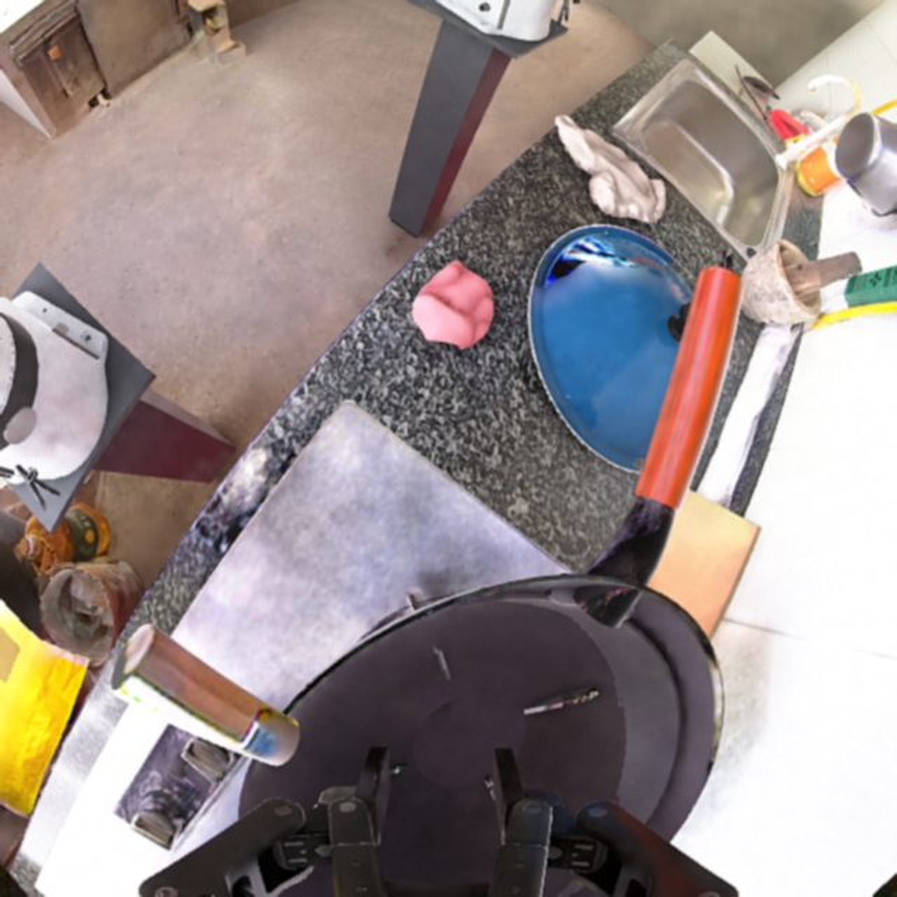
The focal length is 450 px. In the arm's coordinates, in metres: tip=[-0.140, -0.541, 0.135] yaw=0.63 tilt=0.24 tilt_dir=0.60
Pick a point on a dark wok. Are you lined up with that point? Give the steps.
Dark wok: at (709, 332)
Going straight down, the gripper lands at: (398, 664)
Gap right in the picture ≈ 0.164 m
Gap up in the picture ≈ 0.197 m
Picture right, in the arm's axes = (cos(yaw), sin(yaw)) = (cos(0.63), sin(0.63)) = (0.808, 0.589)
Picture up, in the arm's axes = (-sin(yaw), cos(yaw)) = (-0.589, 0.808)
Move = gap right · picture right + gap up · picture up = 0.164 · (0.808, 0.589) + 0.197 · (-0.589, 0.808) = (0.016, 0.256) m
Target = tip + move = (-0.140, -0.541) + (0.016, 0.256) = (-0.124, -0.285) m
Length of the move = √(0.016² + 0.256²) = 0.256 m
Lined up (within 0.02 m)? 0.256 ≥ 0.02, so no
